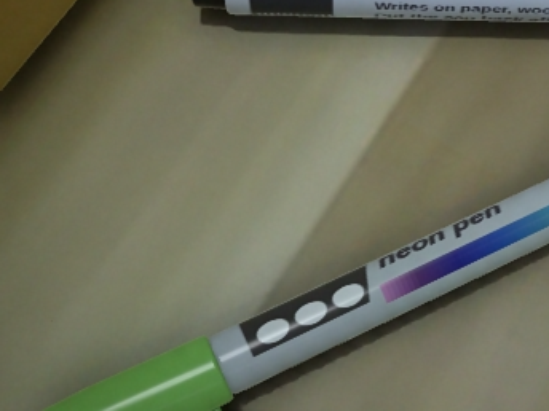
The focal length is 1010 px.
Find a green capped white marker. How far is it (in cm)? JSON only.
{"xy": [260, 333], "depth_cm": 18.7}
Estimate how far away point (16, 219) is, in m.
0.206
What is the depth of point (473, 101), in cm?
22.1
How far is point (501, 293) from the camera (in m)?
0.206
